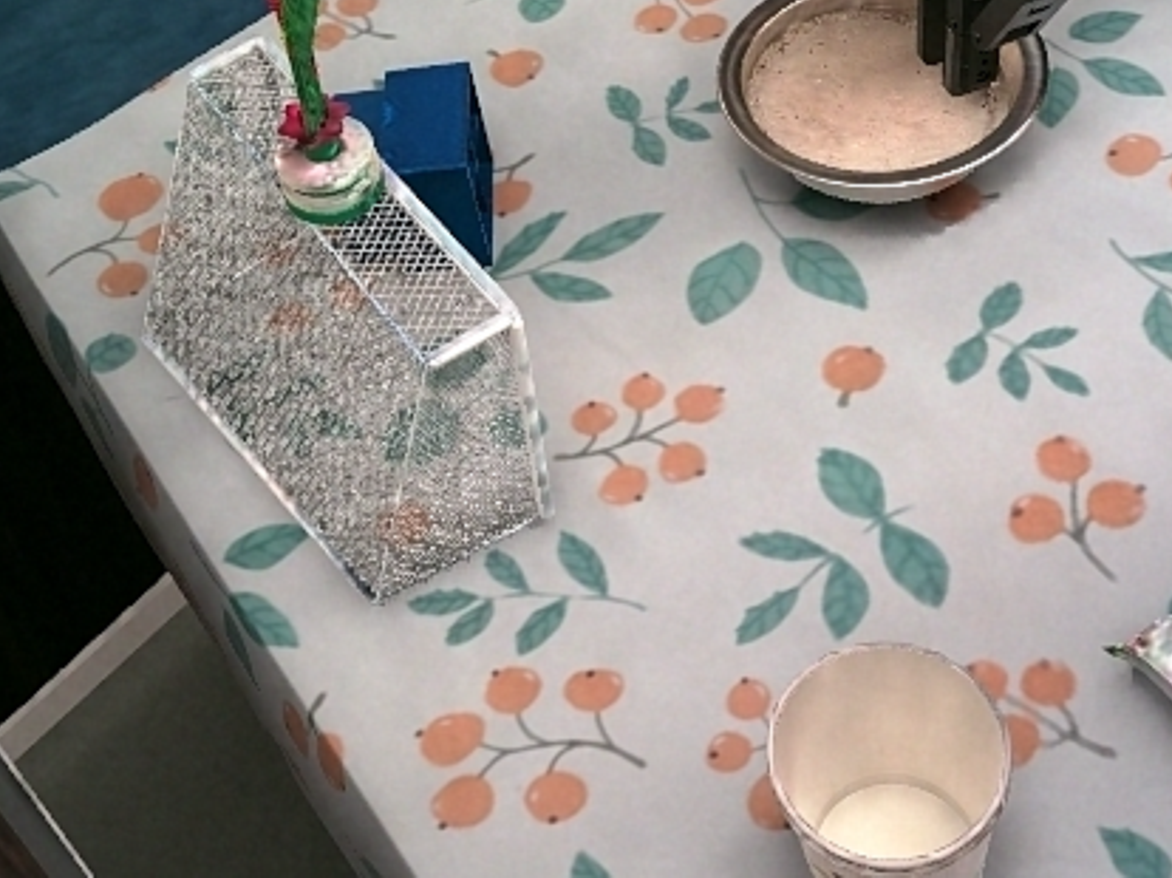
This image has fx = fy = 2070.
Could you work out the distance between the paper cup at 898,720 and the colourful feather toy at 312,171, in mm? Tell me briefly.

Close to 275 mm.

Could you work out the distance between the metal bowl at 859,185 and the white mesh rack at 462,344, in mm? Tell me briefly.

Close to 207 mm.

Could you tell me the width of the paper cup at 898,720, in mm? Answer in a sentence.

I'd estimate 72 mm.

